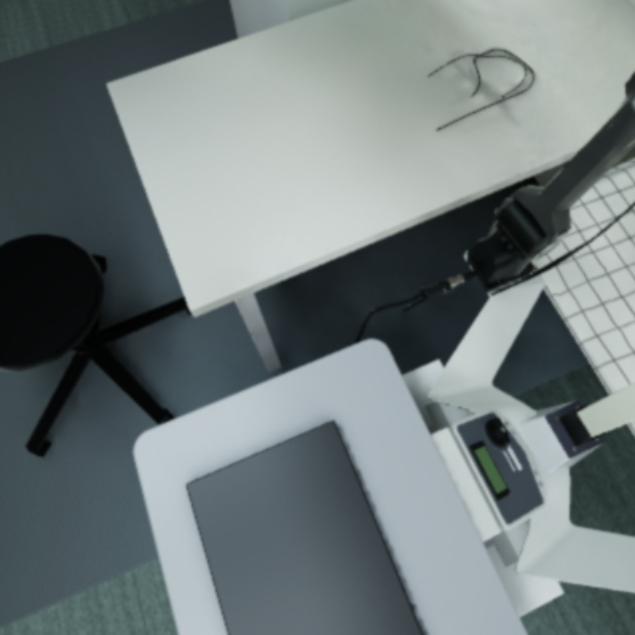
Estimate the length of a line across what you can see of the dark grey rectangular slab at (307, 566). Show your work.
Actual size ≈ 23.1 cm
Edges: (218, 604), (382, 536)
Apparent size = √((382 − 218)² + (604 − 536)²) = 178 px
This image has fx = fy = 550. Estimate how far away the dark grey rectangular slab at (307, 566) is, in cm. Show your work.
Depth = focal length × actual size / apparent size = 550 × 23.1 / 178 = 71.4 cm
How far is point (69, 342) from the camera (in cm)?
125.0
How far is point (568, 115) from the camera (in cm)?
114.3
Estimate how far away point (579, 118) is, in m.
1.139
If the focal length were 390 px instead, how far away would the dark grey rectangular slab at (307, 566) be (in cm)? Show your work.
Depth = focal length × actual size / apparent size = 390 × 23.1 / 178 = 50.6 cm
